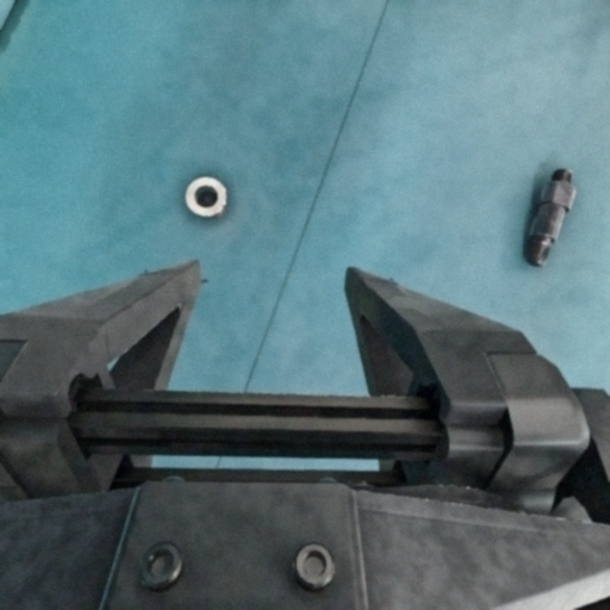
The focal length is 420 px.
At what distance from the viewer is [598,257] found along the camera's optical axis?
28.7cm

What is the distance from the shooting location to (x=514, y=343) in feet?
0.301

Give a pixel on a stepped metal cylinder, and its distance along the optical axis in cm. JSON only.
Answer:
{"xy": [547, 218], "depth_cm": 27.3}

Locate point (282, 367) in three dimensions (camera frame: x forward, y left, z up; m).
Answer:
(0.265, 0.014, -0.040)

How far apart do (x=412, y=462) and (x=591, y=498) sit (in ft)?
0.116

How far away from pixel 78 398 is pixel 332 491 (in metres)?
0.060

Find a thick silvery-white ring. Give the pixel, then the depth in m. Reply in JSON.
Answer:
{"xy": [216, 212], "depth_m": 0.264}

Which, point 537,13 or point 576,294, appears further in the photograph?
point 537,13

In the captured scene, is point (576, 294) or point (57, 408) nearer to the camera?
point (57, 408)

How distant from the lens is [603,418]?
0.281 feet

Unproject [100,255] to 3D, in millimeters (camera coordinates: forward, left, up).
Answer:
(267, 131, 32)

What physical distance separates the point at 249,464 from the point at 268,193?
174mm

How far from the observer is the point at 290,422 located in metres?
0.084

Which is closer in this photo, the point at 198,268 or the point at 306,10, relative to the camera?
the point at 198,268

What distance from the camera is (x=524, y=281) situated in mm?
282

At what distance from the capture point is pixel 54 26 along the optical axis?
283 mm

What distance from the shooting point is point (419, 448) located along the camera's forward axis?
8.8cm

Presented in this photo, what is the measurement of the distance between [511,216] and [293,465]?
221mm

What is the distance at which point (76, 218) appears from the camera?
0.881ft
